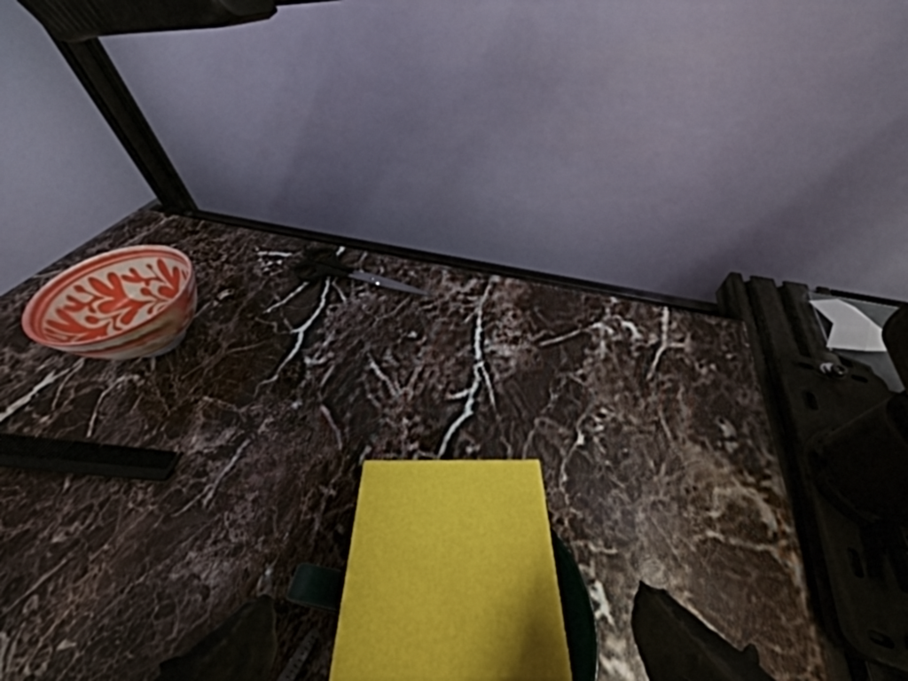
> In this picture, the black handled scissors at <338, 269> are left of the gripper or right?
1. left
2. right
1
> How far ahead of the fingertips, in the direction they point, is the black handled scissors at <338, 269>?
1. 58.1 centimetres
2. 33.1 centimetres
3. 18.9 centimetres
2
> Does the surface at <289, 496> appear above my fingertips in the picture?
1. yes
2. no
1
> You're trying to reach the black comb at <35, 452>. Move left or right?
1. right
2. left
2
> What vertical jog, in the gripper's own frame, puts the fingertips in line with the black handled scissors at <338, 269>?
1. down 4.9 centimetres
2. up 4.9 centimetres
2
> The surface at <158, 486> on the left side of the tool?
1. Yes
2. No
1
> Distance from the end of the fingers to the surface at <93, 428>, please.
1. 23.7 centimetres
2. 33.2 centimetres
2
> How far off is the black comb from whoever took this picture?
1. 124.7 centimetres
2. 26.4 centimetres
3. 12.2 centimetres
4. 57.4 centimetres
2
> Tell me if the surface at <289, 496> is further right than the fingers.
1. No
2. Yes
1
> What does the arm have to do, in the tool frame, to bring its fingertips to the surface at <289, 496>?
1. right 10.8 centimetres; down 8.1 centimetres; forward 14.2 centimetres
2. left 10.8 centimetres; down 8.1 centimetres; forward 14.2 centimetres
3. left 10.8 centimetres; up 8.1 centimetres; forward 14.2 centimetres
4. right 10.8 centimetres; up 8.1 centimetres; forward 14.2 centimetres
2
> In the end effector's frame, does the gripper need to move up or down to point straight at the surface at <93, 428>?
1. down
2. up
1
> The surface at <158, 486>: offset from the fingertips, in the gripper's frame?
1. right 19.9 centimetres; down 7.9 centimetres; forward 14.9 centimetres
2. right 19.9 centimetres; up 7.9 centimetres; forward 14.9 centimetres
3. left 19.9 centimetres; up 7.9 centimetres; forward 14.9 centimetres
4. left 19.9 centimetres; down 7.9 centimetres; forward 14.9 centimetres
4
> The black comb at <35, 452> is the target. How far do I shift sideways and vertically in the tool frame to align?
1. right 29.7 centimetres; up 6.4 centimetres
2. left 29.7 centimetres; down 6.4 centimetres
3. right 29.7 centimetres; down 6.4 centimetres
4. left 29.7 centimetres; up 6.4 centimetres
2
